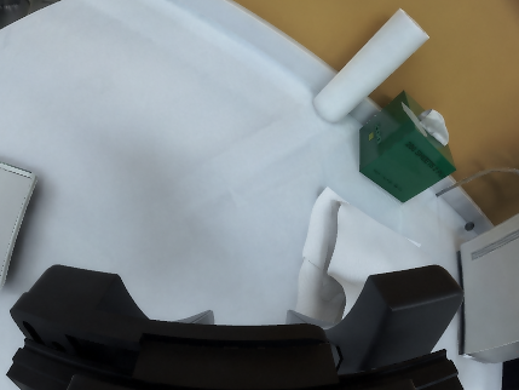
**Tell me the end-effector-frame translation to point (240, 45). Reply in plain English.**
Measured from the fingertips in the gripper's own frame, point (240, 45) lies 0.019 m left, 0.176 m up and 0.389 m forward.

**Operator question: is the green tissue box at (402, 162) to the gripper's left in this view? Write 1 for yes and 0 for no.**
0

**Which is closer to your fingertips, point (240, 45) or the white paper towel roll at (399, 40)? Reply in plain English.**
In the comparison of point (240, 45) and the white paper towel roll at (399, 40), the gripper's nearest is the white paper towel roll at (399, 40).

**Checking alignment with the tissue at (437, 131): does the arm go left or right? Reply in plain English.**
To grasp the tissue at (437, 131), the jaws have to slide right.

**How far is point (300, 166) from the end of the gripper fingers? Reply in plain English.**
From the end effector fingertips to point (300, 166) it is 0.238 m.

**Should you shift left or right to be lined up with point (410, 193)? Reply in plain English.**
With respect to the fingers, point (410, 193) is located on the right.

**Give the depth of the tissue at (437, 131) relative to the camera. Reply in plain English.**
The tissue at (437, 131) appears at a camera distance of 0.353 m.

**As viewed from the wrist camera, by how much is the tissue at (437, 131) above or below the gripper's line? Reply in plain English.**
In the wrist view, the vertical jog that puts the tool tip in line with the tissue at (437, 131) is 0.060 m up.

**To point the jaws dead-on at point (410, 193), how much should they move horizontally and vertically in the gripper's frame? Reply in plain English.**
Aligning the claw with point (410, 193) in the gripper's frame takes 0.268 m right and 0.054 m down.

